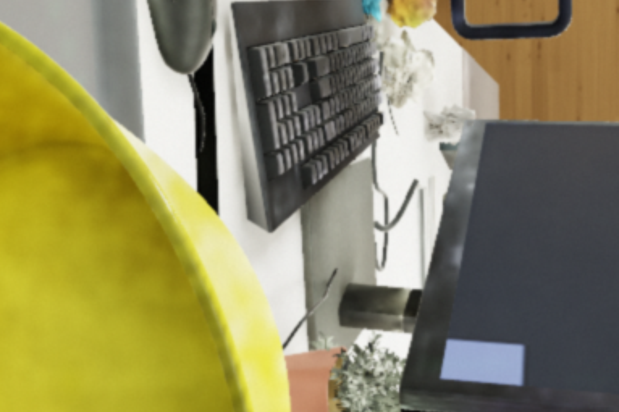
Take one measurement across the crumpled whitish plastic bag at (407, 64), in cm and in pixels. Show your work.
Real span ≈ 10.4 cm
Endpoints: (404, 29), (411, 99)
Apparent span = sqrt((411 - 404)^2 + (99 - 29)^2) = 70 px
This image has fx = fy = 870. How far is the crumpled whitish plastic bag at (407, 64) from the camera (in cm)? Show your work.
Depth = focal length * real span / apparent span = 870 * 10.4 / 70 = 129.3 cm
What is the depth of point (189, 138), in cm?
59.5
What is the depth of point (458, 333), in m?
0.682
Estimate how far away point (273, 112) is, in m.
0.647
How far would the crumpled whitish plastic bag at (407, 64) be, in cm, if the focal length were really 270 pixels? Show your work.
Depth = focal length * real span / apparent span = 270 * 10.4 / 70 = 40.1 cm
